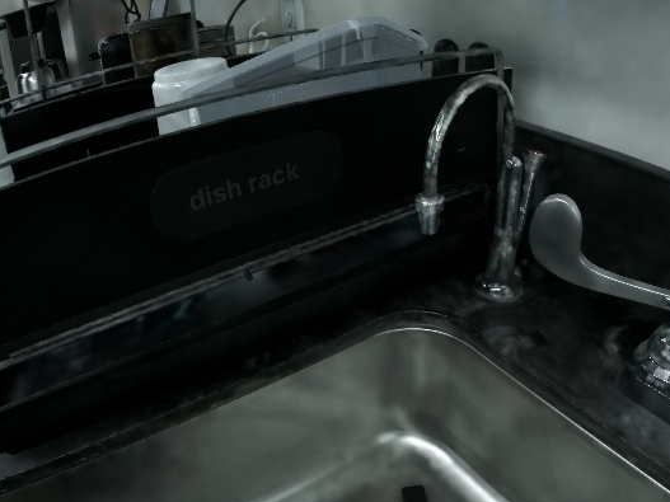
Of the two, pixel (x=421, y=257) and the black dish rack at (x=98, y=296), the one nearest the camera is the black dish rack at (x=98, y=296).
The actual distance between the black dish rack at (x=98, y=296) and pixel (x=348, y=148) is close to 6 in.
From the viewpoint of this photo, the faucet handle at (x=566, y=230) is 9 in away.
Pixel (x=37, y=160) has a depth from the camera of 16 in.
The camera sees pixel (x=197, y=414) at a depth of 11 in.
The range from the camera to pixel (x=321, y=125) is 10 in.
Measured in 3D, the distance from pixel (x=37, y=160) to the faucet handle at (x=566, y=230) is 18 in.
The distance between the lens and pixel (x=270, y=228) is 11 in.
